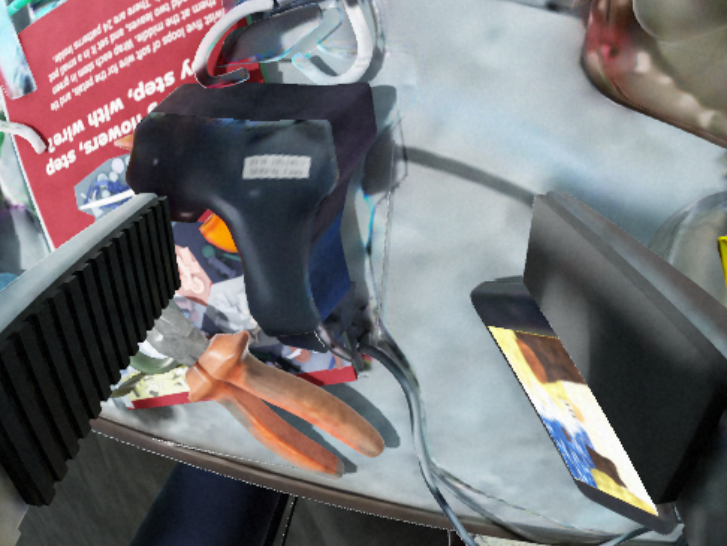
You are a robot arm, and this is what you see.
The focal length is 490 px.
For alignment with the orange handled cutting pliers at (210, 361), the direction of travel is left.
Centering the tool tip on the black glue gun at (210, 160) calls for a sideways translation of 61 mm left.
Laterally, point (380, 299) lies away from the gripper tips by 11 mm right.
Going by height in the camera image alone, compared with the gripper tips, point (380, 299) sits lower.
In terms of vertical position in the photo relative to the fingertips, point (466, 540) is further down.
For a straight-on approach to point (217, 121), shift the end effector 57 mm left and 13 mm up.
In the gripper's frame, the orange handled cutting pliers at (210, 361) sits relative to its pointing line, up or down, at 102 mm down.
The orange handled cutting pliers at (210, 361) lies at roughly 238 mm from the camera.
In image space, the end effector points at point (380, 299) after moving down.
